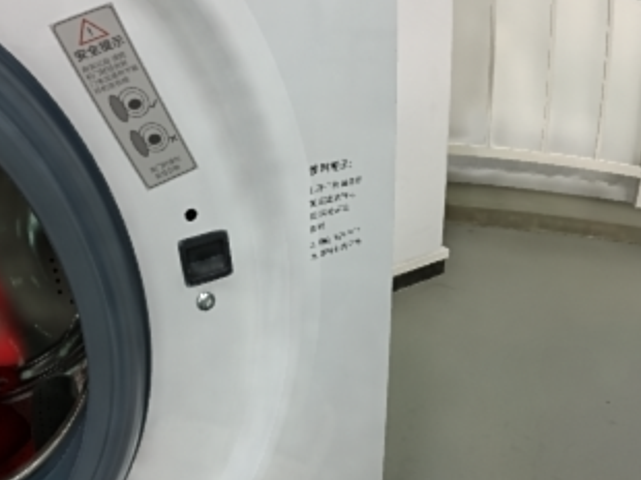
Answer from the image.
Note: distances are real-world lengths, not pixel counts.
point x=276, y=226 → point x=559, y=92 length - 174.4 cm
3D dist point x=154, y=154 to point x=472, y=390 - 76.5 cm
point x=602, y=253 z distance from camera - 134.6 cm
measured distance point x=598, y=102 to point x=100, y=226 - 186.8 cm
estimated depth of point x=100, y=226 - 18.1 cm
